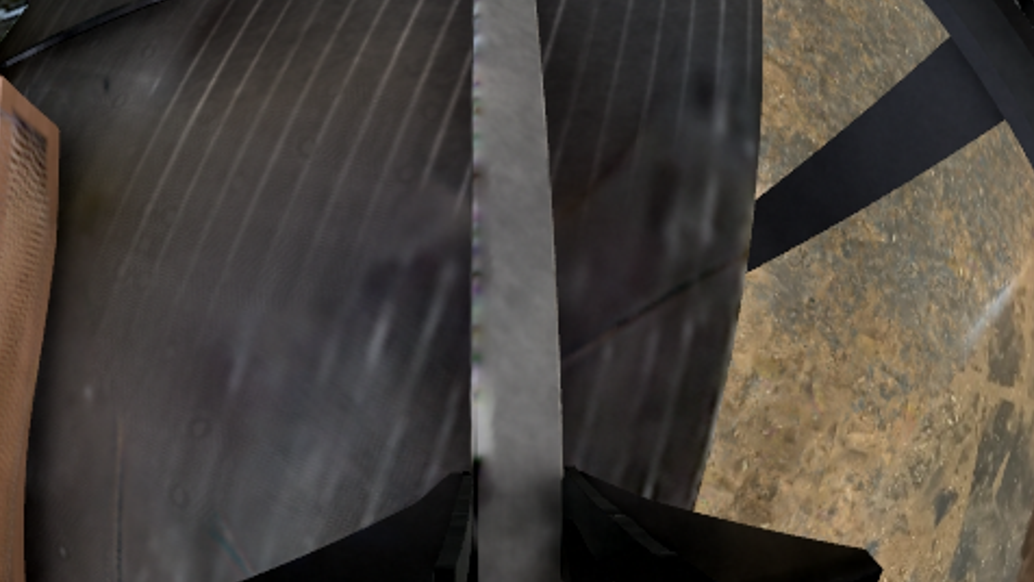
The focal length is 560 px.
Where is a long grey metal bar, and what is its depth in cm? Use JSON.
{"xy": [505, 27], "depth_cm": 16.0}
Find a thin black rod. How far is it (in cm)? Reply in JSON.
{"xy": [103, 20], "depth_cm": 18.6}
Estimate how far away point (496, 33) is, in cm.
15.8
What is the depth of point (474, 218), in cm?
13.4
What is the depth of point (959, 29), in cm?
18.9
